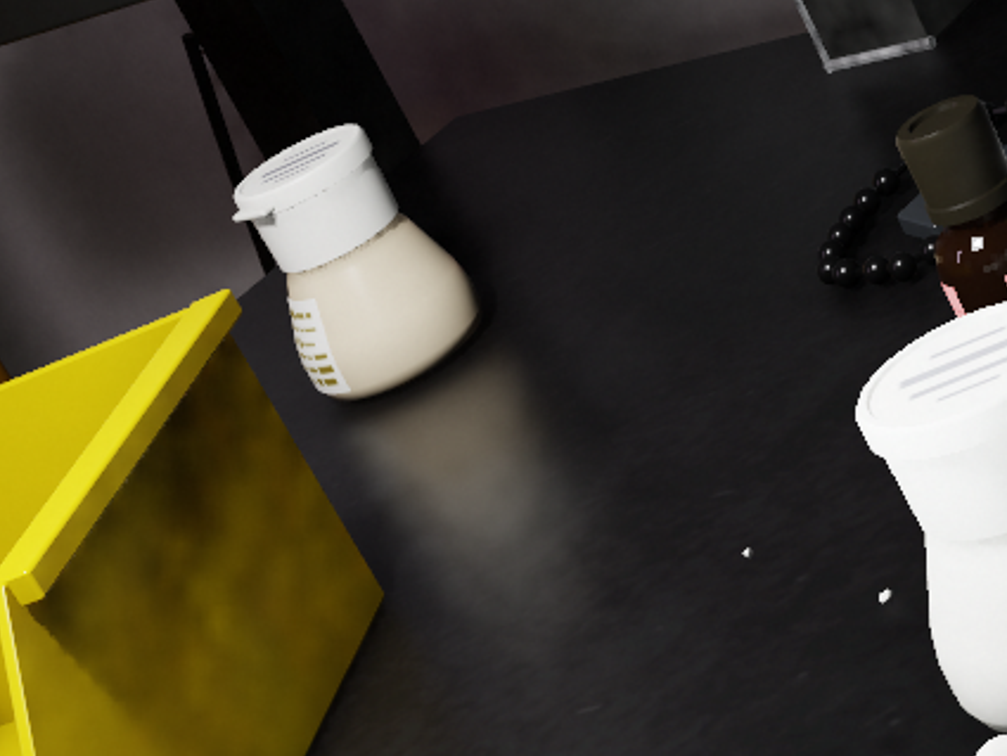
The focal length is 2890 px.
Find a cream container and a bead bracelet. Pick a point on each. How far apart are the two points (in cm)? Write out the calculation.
Cream container: at (392, 342), depth ≈ 75.1 cm
Bead bracelet: at (837, 240), depth ≈ 69.0 cm
Gap in the image plane ≈ 11.5 cm
Depth gap = 75.1 - 69.0 = 6.1 cm
Distance = √(gap in the image plane² + depth gap²) = √(11.5² + 6.1²) = 13.0 cm
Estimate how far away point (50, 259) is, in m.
1.286
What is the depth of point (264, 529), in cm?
59.8
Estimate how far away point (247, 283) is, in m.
1.216
